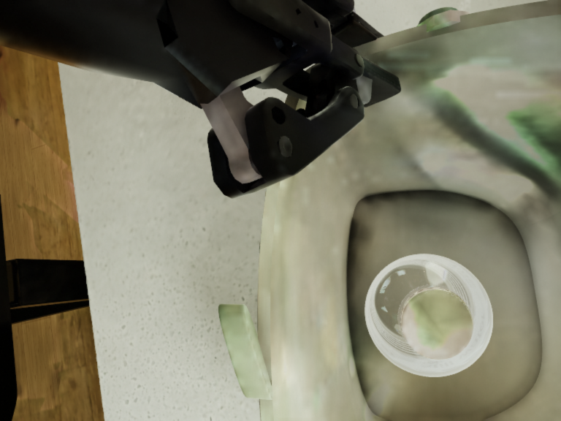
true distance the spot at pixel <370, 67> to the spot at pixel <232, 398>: 331 millimetres.
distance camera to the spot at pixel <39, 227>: 1565 millimetres.
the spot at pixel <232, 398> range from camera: 372 millimetres.
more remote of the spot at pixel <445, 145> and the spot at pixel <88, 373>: The spot at pixel <88, 373>.
